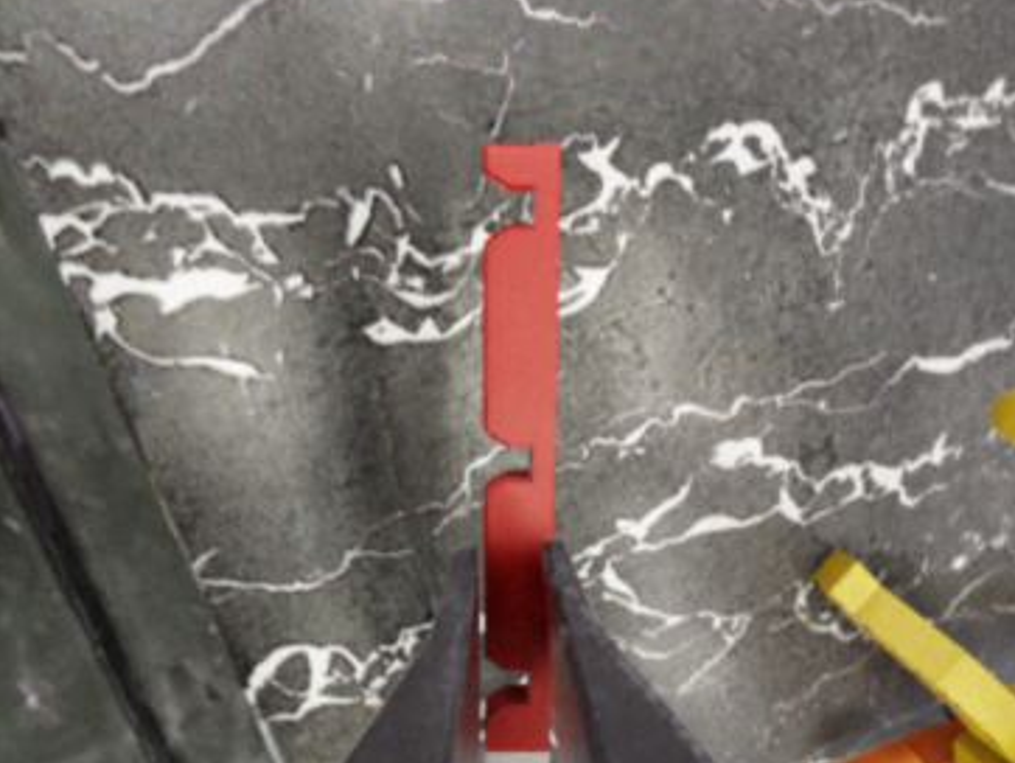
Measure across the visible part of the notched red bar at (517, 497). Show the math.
True span ≈ 1.5 cm
Edge pixels: (482, 497), (554, 497)
Span in the image = 554 - 482 = 72 px
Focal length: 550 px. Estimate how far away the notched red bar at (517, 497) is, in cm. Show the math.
Distance = focal length * true span / span in the image = 550 * 1.5 / 72 = 11.5 cm
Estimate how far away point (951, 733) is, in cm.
22.9
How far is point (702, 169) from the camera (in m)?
0.180
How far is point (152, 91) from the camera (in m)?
0.141
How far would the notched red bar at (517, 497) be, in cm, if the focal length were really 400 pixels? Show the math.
Distance = focal length * true span / span in the image = 400 * 1.5 / 72 = 8.3 cm
